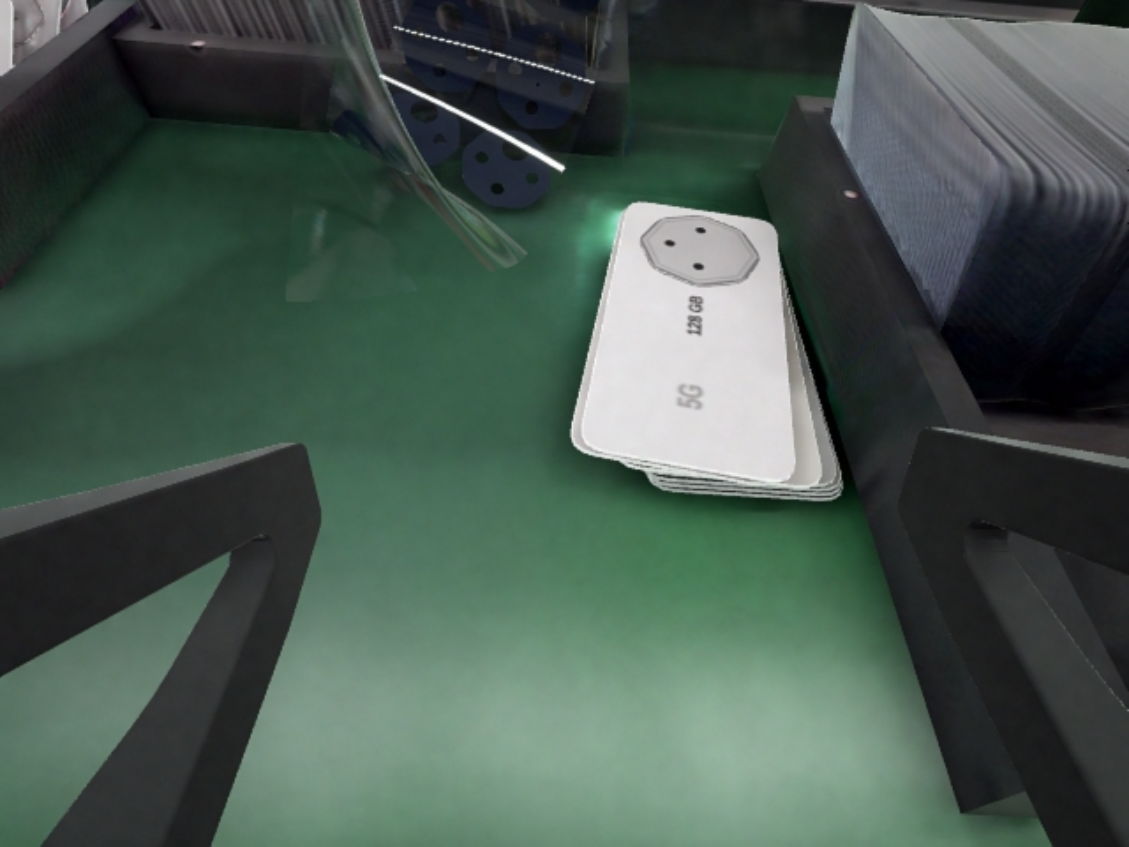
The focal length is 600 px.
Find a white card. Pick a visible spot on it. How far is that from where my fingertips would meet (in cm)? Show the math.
Where the fingertips would meet: pixel (607, 475), depth: about 9.0 cm
White card: pixel (729, 382), depth: about 23.2 cm
Forward = object depth - fingertip depth = 23.2 - 9.0 = 14.2 cm
Right of the fingertips: about 5.7 cm
Down from the fingertips: about -2.4 cm
Distance = sqrt(forward^2 + right^2 + down^2) = sqrt(14.2^2 + 5.7^2 + (-2.4)^2) = 15.5 cm
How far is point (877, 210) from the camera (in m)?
0.273
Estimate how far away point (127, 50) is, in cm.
34.8
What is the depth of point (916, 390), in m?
0.203
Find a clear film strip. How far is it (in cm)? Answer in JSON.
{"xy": [431, 122], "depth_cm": 33.5}
